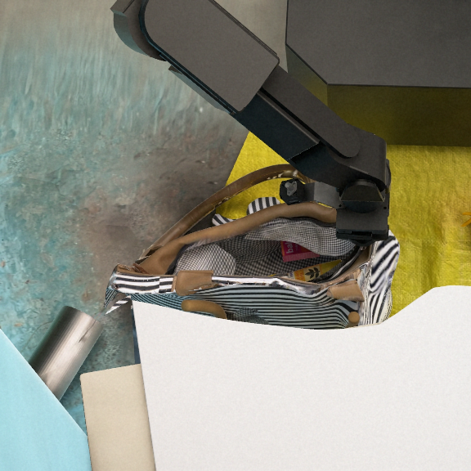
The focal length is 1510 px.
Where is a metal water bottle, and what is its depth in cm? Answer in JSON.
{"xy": [75, 332], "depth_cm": 216.0}
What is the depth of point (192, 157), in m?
2.316
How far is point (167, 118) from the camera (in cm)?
234.1
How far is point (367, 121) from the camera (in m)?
2.207
